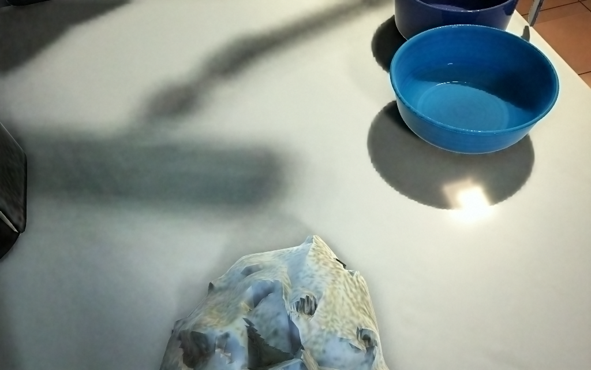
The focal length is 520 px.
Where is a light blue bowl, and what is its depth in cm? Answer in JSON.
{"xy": [474, 84], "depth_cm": 42.7}
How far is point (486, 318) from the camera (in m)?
0.311
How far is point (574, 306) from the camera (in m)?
0.313
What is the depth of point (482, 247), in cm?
34.1
